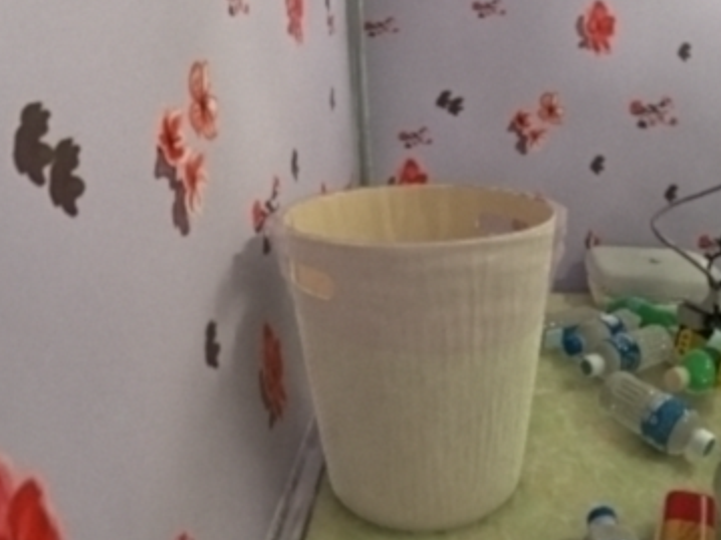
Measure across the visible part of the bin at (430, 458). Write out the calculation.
True span ≈ 20.5 cm
Edges: (317, 419), (527, 424)
Span in pixels = sqrt((527 - 317)^2 + (424 - 419)^2) = 210 px
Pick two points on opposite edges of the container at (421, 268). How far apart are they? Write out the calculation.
True span ≈ 22.7 cm
Edges: (281, 268), (555, 268)
Span in pixels = 555 - 281 = 274 px
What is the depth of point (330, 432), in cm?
51.6
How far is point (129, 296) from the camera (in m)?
0.308
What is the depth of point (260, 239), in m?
0.555
